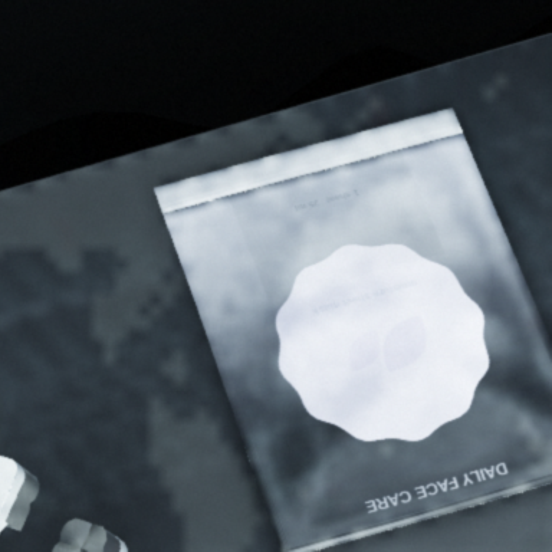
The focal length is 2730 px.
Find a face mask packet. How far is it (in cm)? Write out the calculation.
Pixel: (351, 316)
Opposite edges: (224, 388), (531, 297)
Span in the image = √((531 - 224)² + (388 - 297)²) = 320 px
True span ≈ 13.3 cm
Depth = focal length · true span / span in the image = 2730 · 13.3 / 320 = 113.5 cm
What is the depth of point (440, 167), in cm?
114.1
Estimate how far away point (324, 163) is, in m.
1.140
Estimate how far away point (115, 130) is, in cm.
187.9
